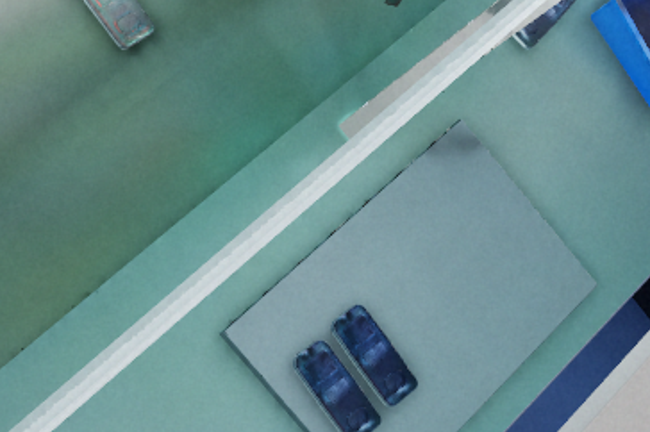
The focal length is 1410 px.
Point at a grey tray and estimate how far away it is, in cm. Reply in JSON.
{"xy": [506, 275], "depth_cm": 164.5}
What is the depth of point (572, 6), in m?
1.787
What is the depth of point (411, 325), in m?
1.581
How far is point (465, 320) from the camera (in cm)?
161.0
